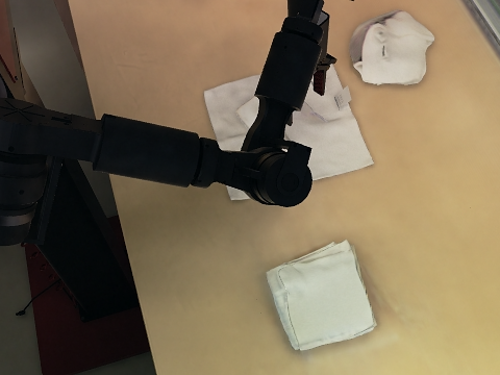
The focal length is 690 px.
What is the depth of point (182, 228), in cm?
137.8
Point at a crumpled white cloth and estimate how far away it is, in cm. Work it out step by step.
Pixel: (386, 36)
Edges: (349, 47), (428, 47)
Size in the image = 428 - 349 = 79 px
Real size ≈ 17.5 cm
Depth = focal length × real size / size in the image = 690 × 17.5 / 79 = 152.8 cm
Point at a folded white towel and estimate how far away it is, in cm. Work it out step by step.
Pixel: (333, 292)
Edges: (311, 256), (339, 341)
Size in the image = √((339 - 311)² + (341 - 256)²) = 89 px
Real size ≈ 16.7 cm
Depth = focal length × real size / size in the image = 690 × 16.7 / 89 = 129.5 cm
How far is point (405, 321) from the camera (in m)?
1.24
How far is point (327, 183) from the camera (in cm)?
140.4
